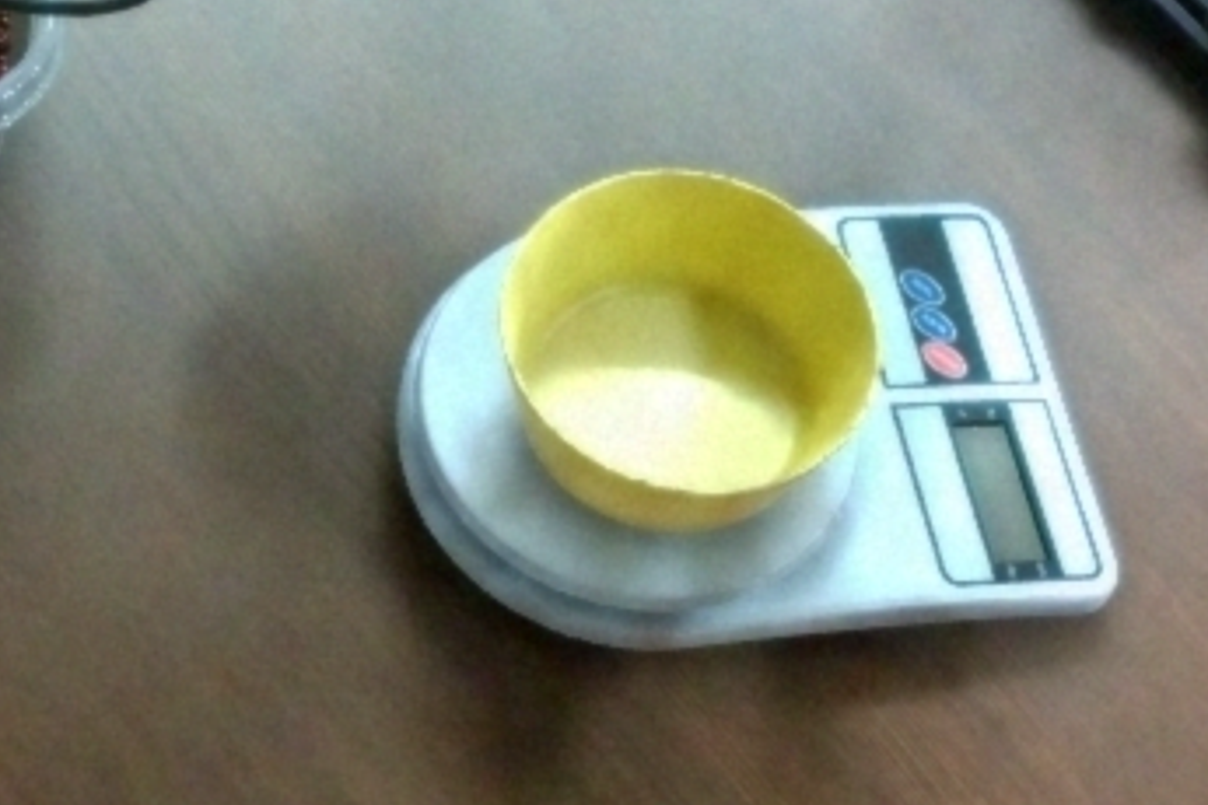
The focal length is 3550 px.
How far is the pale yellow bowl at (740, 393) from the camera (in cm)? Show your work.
True size ≈ 11.8 cm
Edge pixels: (533, 451), (826, 231)
Apparent size = sqrt((826 - 533)^2 + (451 - 231)^2) = 366 px
Depth = focal length * true size / apparent size = 3550 * 11.8 / 366 = 114.5 cm
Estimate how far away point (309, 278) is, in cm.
120.9
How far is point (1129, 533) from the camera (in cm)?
116.7
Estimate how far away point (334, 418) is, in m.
1.178
